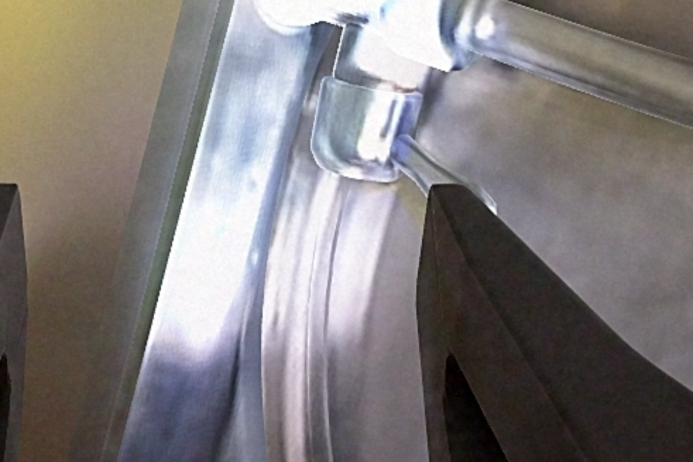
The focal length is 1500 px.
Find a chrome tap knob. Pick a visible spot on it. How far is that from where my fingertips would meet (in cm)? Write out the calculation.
Where the fingertips would meet: at (222, 236), depth ≈ 13.2 cm
Chrome tap knob: at (373, 126), depth ≈ 46.1 cm
Ahead = object depth − fingertip depth = 46.1 − 13.2 = 32.9 cm
Right of the fingertips ≈ 5.5 cm
Down from the fingertips ≈ -0.3 cm
Straight-line distance = √(ahead² + right² + down²) = √(32.9² + 5.5² + (-0.3)²) = 33.4 cm
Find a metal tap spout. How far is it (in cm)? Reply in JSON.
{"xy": [647, 78], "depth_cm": 39.3}
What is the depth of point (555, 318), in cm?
10.1
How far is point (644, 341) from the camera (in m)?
0.426
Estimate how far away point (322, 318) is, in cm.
50.5
